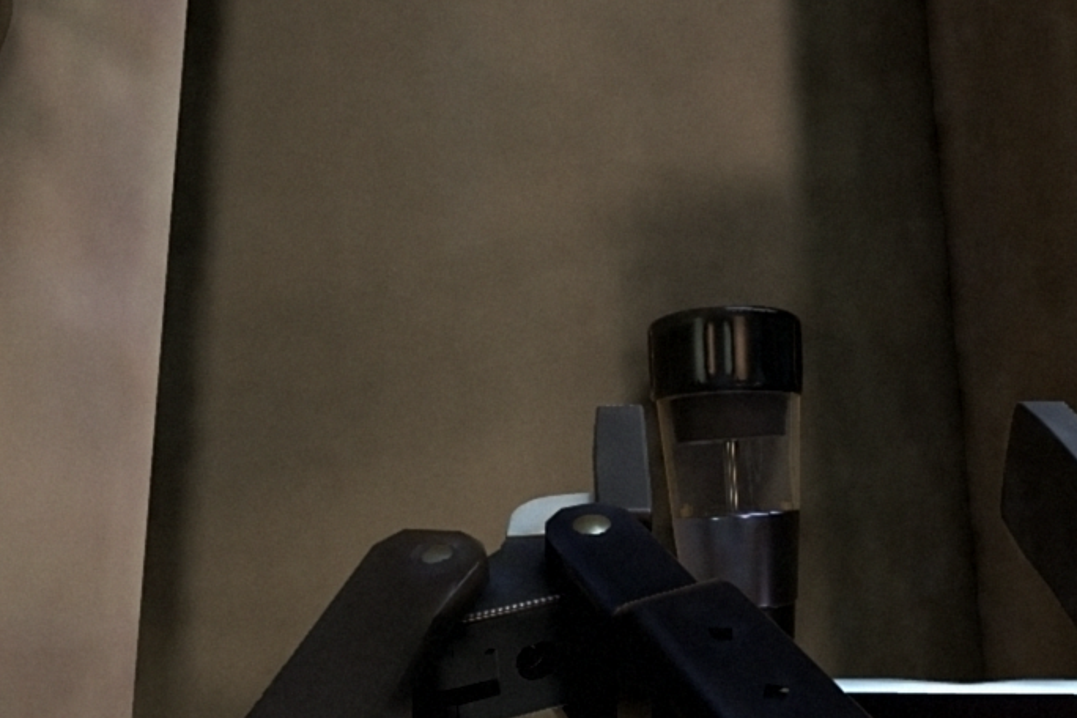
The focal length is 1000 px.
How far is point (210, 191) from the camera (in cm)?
46.3
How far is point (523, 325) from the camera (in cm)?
43.6
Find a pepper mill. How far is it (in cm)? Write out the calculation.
Pixel: (718, 397)
Opposite edges: (722, 305), (733, 514)
Span in pixels = sqrt((733 - 722)**2 + (514 - 305)**2) = 209 px
True span ~ 7.6 cm
Depth = focal length * true span / span in pixels = 1000 * 7.6 / 209 = 36.4 cm
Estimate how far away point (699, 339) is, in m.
0.367
